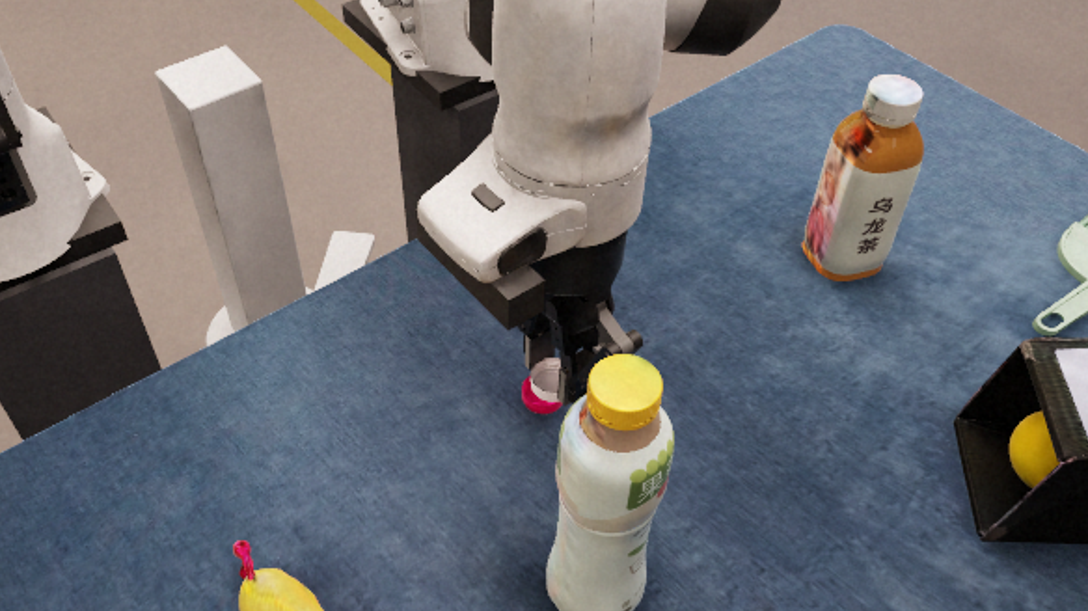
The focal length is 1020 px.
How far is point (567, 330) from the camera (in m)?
0.65
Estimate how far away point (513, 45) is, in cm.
49.3
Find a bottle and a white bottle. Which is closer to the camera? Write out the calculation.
Bottle: pixel (839, 230), depth ≈ 83.8 cm
White bottle: pixel (613, 529), depth ≈ 57.8 cm
Compare the depths: 57.8 < 83.8
Answer: white bottle
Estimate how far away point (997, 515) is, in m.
0.72
